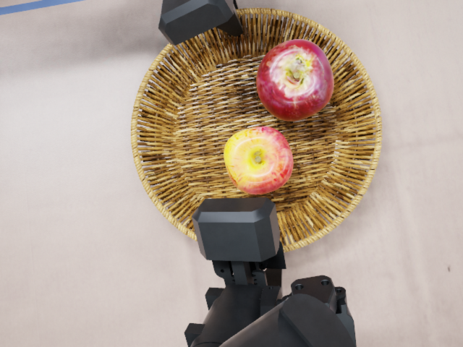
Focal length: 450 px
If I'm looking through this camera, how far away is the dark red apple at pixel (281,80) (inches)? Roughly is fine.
Maybe 17 inches.
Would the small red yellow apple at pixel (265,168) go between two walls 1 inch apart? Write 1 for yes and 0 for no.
0
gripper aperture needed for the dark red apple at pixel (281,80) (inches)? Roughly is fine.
Close to 3 inches.
